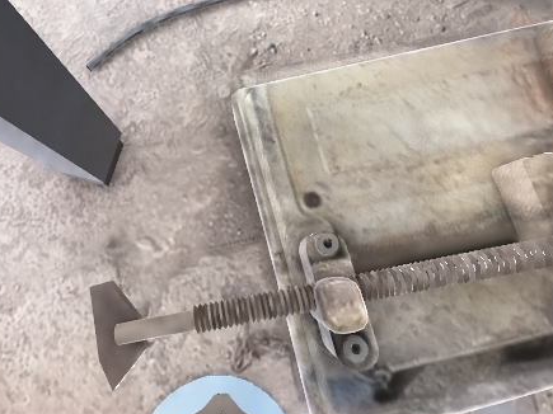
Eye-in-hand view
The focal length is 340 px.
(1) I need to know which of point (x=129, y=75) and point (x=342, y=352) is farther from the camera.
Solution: point (x=129, y=75)
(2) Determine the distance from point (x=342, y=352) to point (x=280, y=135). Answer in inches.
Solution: 5.2
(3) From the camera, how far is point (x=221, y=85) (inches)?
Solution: 11.9
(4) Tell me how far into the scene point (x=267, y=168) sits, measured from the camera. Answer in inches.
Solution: 9.0
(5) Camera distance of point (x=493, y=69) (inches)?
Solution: 10.3
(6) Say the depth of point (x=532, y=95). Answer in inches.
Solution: 10.3
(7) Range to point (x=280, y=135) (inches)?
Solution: 9.1
